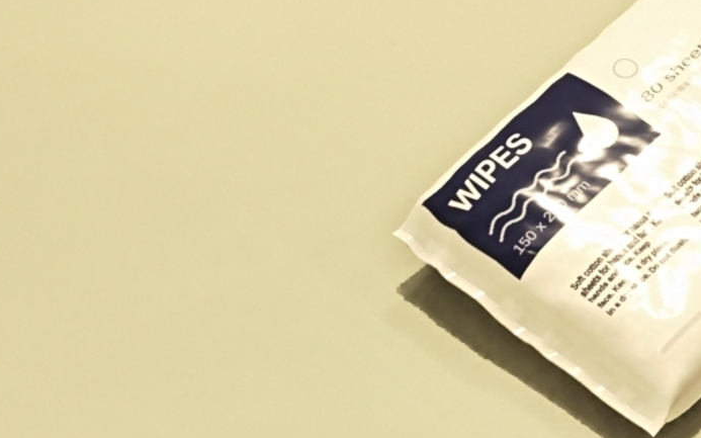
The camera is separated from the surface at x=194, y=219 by 827 mm.
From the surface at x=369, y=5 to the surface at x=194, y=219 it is 98 mm.
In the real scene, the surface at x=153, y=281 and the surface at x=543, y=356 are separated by 129 mm, point to point.
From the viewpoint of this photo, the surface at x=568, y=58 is 838 mm away.
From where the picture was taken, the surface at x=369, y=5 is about 858 mm away.
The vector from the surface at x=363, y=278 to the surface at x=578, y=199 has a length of 85 mm.
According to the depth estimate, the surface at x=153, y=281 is 817 mm from the camera.
